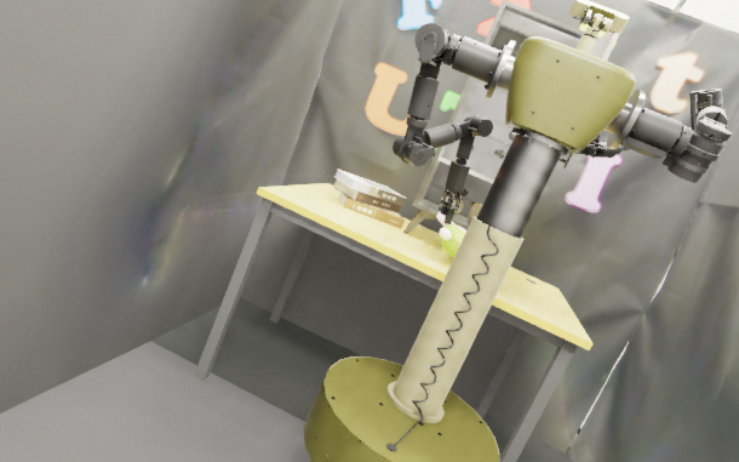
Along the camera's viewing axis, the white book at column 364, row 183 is 2.07 m out.
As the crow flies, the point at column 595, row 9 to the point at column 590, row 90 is 0.26 m.
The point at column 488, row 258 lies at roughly 1.46 m from the camera.
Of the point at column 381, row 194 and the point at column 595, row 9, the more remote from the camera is the point at column 381, row 194.
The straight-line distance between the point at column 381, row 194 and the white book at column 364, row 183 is 0.10 m.
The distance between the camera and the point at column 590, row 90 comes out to 1.34 m.
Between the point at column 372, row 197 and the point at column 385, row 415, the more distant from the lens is the point at column 372, row 197.
